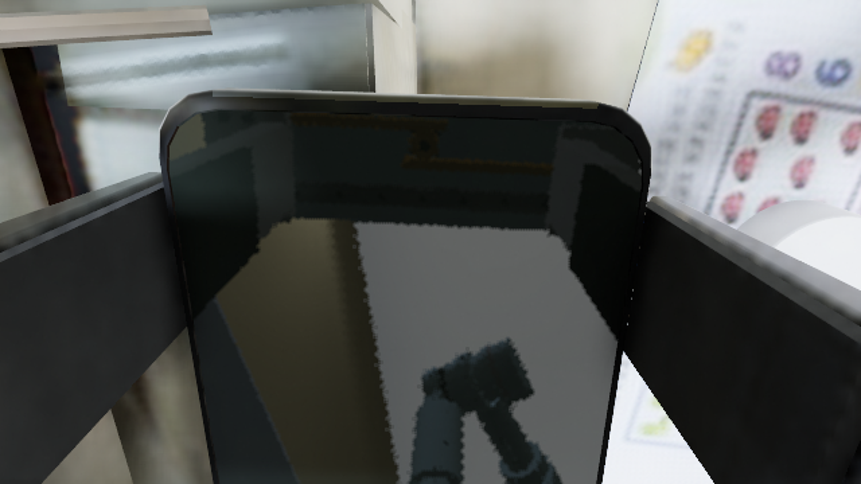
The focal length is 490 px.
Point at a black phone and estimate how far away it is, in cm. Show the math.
Position in the image: (501, 280)
Opposite edges: (180, 285), (633, 285)
Span in the image = 633 - 180 = 453 px
True span ≈ 8.3 cm
Depth = focal length × true span / span in the image = 490 × 8.3 / 453 = 9.0 cm
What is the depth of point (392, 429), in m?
0.100
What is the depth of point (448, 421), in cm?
9.9
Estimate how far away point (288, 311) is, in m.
0.091
